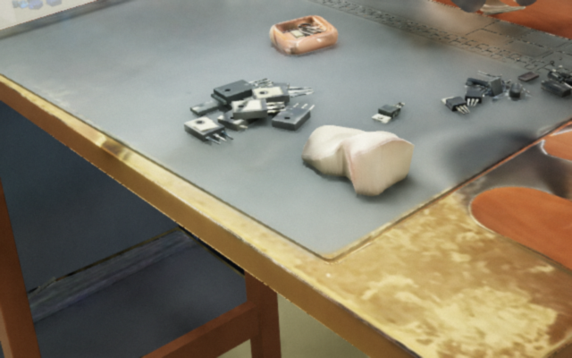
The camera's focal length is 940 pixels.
Please compare the large transistor at pixel (273, 93) and pixel (147, 221) and say which is nearer to the camera. -> The large transistor at pixel (273, 93)
Now find how far pixel (498, 4) is from pixel (220, 29). -> 20.4 cm
How far is pixel (498, 4) from where the picture was taken? -> 66.3 cm
Give the depth of pixel (232, 205) relative to the camera. -> 48.4 cm
Does the gap between the lens and pixel (187, 54) exceed 100 cm? -> No
The large transistor at pixel (273, 93) and pixel (187, 54): distance? -> 11.8 cm
